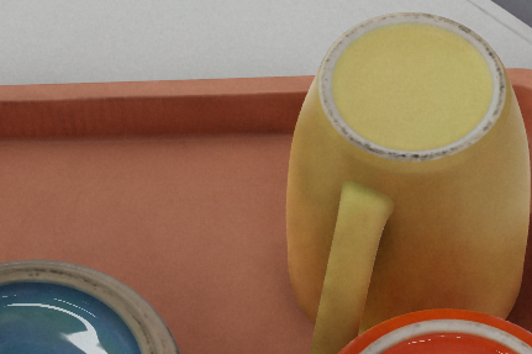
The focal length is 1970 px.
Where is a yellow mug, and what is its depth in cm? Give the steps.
Pixel: (431, 160)
Endpoints: (287, 183), (530, 183)
Size in the image = 530 − 287 = 243 px
Real size ≈ 7.5 cm
Distance from the camera = focal length × real size ÷ size in the image = 1970 × 7.5 ÷ 243 = 60.8 cm
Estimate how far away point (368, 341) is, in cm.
56.3
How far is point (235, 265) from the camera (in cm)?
67.6
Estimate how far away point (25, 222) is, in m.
0.686
